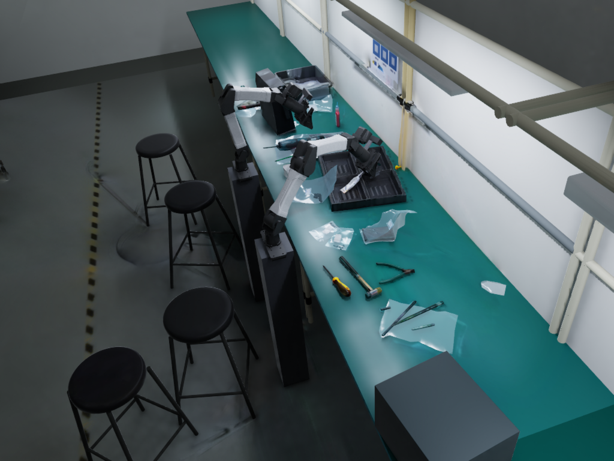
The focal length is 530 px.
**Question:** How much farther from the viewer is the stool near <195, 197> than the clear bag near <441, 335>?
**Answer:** Roughly 4.4 feet farther from the camera.

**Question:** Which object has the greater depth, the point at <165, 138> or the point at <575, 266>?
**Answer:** The point at <165, 138> is farther.

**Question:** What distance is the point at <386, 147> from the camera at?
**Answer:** The point at <386, 147> sits about 9.4 feet away.

